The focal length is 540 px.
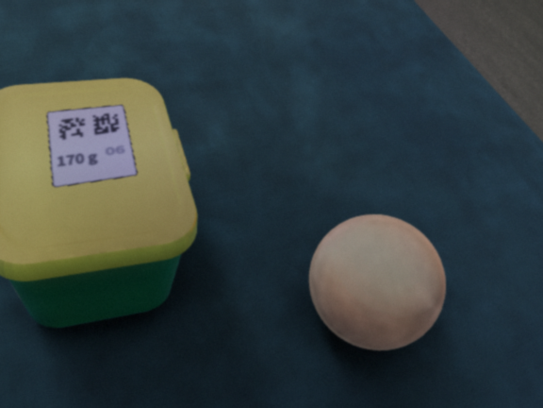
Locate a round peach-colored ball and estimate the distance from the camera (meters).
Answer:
(363, 299), 0.223 meters

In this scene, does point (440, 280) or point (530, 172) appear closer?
point (440, 280)

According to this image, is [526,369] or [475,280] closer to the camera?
[526,369]

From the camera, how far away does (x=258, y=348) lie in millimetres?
251

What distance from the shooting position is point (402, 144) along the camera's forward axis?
356 millimetres

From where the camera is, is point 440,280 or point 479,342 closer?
point 440,280

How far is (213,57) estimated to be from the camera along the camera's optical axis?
1.220 feet

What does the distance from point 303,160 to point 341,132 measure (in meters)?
0.04

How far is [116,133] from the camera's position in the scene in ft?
0.73

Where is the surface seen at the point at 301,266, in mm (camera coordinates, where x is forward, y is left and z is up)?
(283, -16, -33)

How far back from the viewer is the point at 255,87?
362 millimetres

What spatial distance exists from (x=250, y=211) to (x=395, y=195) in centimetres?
9.2

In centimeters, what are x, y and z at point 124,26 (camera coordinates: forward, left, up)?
(37.3, 9.9, 12.0)

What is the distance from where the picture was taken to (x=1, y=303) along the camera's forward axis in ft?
0.80

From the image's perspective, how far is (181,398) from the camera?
232 mm

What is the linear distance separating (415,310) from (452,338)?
6.4 centimetres

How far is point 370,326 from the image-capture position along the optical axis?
22.6cm

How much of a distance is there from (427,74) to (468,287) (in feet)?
0.61
